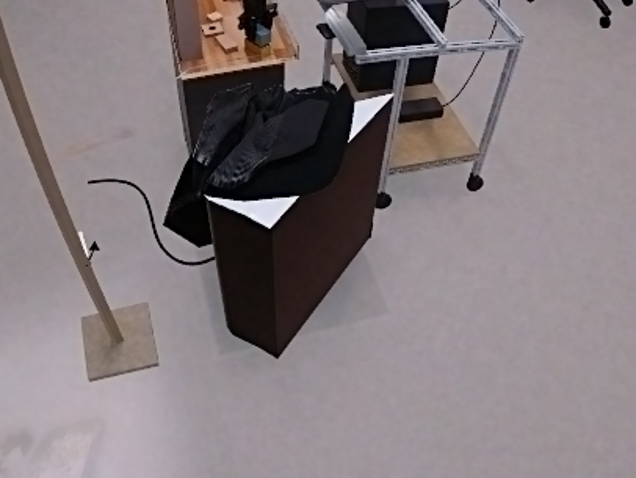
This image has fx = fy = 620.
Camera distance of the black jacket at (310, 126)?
Its depth is about 1.15 meters.
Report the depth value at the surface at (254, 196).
Estimated at 1.10 meters.
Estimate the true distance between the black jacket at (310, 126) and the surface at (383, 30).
That's roughly 0.67 meters.
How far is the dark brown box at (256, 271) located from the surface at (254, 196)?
Estimated: 0.19 meters.
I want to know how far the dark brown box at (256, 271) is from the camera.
Close to 1.22 meters.
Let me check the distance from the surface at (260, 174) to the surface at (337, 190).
Straight line: 0.22 meters.
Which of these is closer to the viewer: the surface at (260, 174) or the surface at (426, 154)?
The surface at (260, 174), it seems.
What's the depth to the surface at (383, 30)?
1.66 meters or so.
